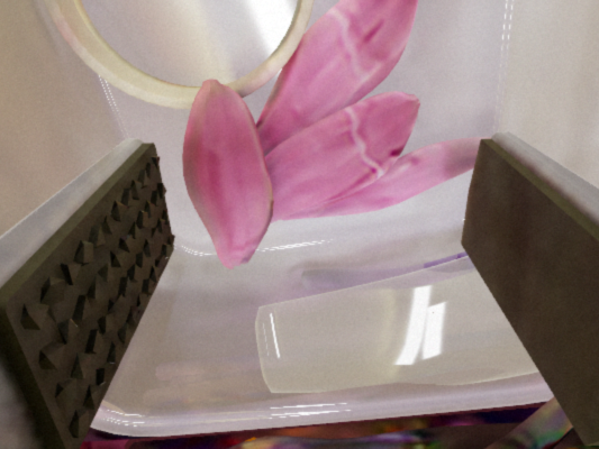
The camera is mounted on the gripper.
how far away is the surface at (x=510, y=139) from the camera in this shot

8.0 cm

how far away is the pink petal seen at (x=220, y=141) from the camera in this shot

9.3 cm

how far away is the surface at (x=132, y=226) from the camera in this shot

7.3 cm

